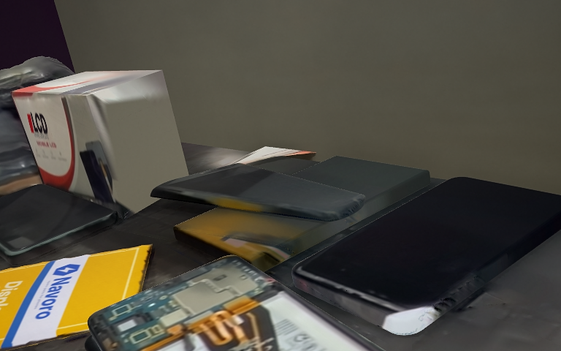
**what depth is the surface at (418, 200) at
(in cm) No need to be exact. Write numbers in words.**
Thirty-four centimetres

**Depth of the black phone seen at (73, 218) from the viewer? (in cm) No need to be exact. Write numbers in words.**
Forty-four centimetres

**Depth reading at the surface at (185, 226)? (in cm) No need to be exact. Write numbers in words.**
Thirty-seven centimetres

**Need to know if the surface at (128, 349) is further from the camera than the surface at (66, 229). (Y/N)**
N

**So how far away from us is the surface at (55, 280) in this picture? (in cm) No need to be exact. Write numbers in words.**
Thirty-four centimetres

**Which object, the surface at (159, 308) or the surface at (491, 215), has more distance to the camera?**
The surface at (491, 215)

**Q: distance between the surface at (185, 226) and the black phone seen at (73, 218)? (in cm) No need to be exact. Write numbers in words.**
Eleven centimetres

